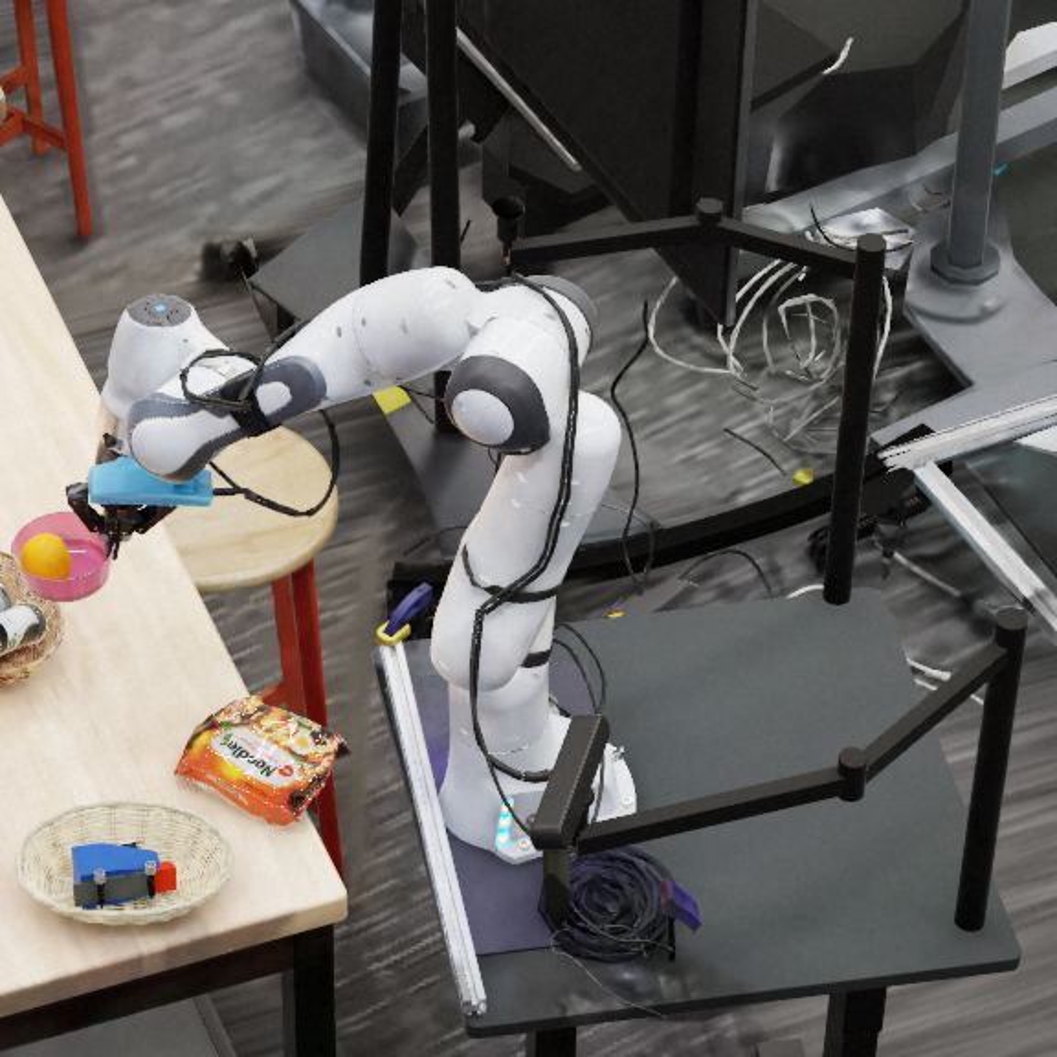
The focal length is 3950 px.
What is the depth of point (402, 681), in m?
4.650
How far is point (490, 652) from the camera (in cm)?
418.5
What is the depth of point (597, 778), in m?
4.450
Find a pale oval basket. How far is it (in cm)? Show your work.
Pixel: (48, 892)
Edges: (14, 862), (234, 862)
Span in pixels = 234 - 14 = 220 px
Physical span ≈ 23.7 cm
Depth = focal length × physical span / span in pixels = 3950 × 23.7 / 220 = 425.5 cm
